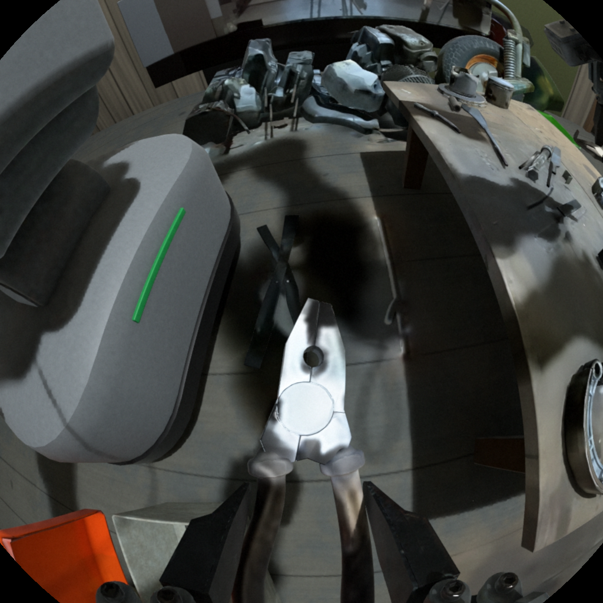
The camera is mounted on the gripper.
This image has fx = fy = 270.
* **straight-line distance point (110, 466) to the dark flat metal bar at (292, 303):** 51.0 centimeters.
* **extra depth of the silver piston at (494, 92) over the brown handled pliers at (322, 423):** 22.3 centimeters.
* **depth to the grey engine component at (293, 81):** 61.3 centimeters.
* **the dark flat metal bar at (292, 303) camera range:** 46.3 centimeters.
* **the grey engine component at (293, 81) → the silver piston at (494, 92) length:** 56.4 centimeters.
